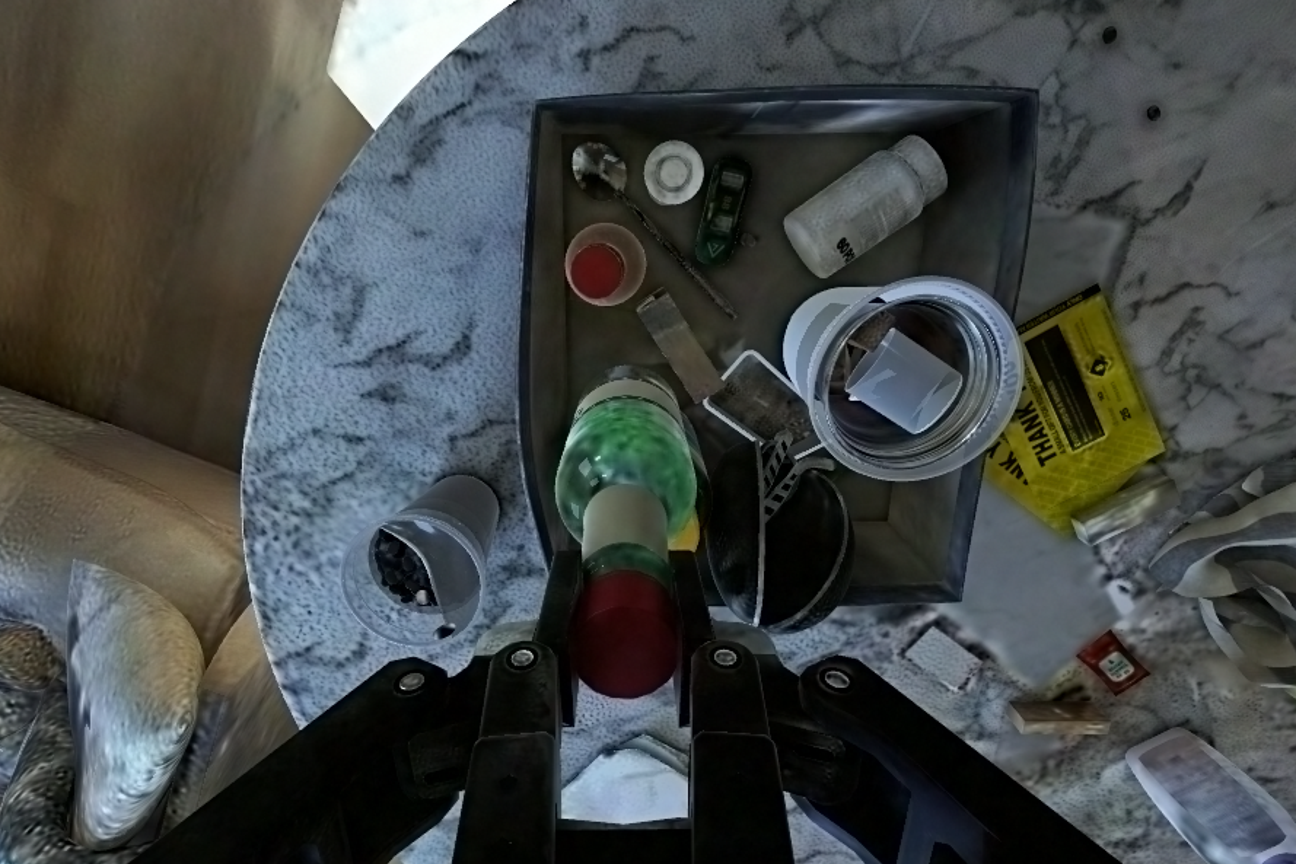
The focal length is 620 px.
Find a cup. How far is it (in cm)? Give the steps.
Position in the image: (451, 568)
Edges: (355, 616), (495, 530)
Span in pixels = √((495 − 355)² + (616 − 530)²) = 164 px
Actual span ≈ 11.0 cm
Depth = focal length × actual span / span in pixels = 620 × 11.0 / 164 = 41.6 cm
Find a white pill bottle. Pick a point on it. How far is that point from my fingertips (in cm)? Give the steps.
Where the fingertips would meet: at (624, 582), depth ≈ 15.8 cm
White pill bottle: at (830, 226), depth ≈ 40.3 cm
Forward = object depth − fingertip depth = 40.3 − 15.8 = 24.5 cm
Right of the fingertips ≈ 13.3 cm
Down from the fingertips ≈ -16.6 cm
Straight-line distance = √(forward² + right² + down²) = √(24.5² + 13.3² + (-16.6)²) = 32.4 cm
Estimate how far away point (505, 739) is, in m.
0.089
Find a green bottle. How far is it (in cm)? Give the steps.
Position in the image: (634, 437)
Edges: (557, 472), (696, 484)
Span in pixels = √((696 − 557)² + (484 − 472)²) = 140 px
Actual span ≈ 4.6 cm
Depth = focal length × actual span / span in pixels = 620 × 4.6 / 140 = 20.4 cm
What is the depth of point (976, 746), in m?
0.578
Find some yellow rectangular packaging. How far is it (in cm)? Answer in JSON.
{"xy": [1064, 427], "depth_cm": 48.9}
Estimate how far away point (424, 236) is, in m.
0.459
